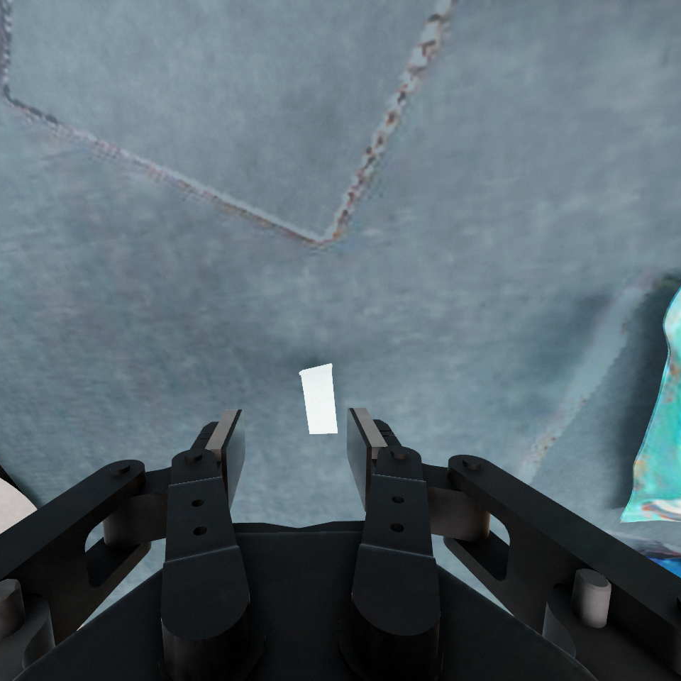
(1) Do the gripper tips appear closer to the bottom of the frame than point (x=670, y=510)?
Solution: no
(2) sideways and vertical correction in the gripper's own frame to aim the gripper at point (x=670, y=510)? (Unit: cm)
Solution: right by 24.3cm; down by 8.9cm
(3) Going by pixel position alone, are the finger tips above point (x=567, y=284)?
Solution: no
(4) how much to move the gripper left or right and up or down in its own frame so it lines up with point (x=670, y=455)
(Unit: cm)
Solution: right by 21.7cm; down by 4.1cm
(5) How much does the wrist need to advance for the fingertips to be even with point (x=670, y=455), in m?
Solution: roughly 0.061m
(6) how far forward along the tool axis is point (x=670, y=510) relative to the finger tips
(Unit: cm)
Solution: roughly 7.8cm
